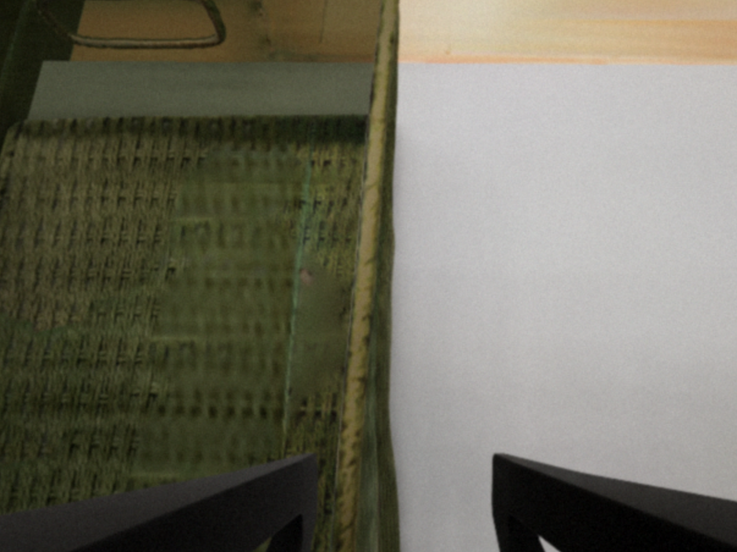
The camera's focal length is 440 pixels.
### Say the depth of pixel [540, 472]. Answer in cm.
approximately 6.7 cm

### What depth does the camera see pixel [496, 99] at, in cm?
approximately 29.5 cm

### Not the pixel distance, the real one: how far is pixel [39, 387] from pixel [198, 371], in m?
approximately 0.093 m

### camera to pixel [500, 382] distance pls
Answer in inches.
approximately 9.8 in

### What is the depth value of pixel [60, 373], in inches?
approximately 10.7 in

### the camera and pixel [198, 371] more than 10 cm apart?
yes

